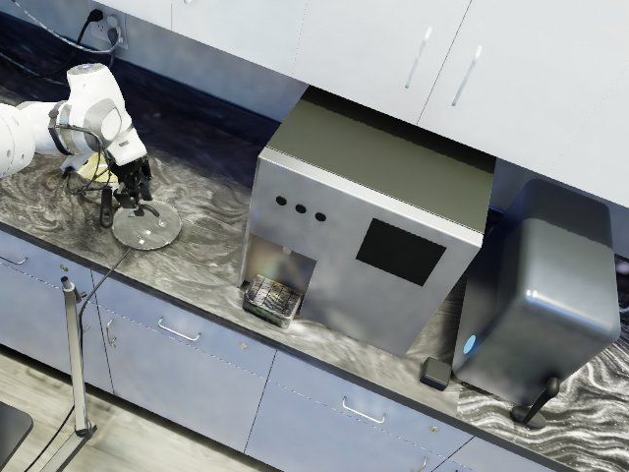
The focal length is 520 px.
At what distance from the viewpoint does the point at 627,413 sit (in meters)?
1.220

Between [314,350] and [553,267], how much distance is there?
0.523 meters

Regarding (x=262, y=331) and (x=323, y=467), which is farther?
(x=323, y=467)

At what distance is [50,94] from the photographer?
1523mm

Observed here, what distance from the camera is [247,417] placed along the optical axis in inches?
59.49

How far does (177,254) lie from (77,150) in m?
0.371

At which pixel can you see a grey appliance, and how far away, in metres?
[552, 249], 1.026 metres

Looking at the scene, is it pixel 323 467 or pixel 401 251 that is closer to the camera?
pixel 401 251

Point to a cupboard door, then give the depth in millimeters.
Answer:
(229,405), 1496 millimeters

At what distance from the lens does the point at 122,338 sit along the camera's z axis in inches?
56.42

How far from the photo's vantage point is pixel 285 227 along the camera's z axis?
1.016 metres

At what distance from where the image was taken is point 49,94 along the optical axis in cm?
152.2

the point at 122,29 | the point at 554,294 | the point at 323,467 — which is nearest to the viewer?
the point at 554,294

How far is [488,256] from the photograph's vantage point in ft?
4.080

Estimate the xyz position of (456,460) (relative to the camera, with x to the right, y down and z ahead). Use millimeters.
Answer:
(347, 549, 1265)

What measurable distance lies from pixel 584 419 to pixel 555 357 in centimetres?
29.6

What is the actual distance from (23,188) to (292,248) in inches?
28.71

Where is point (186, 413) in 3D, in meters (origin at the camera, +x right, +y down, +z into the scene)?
(-0.411, 0.568, 1.651)

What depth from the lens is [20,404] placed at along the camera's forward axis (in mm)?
1768
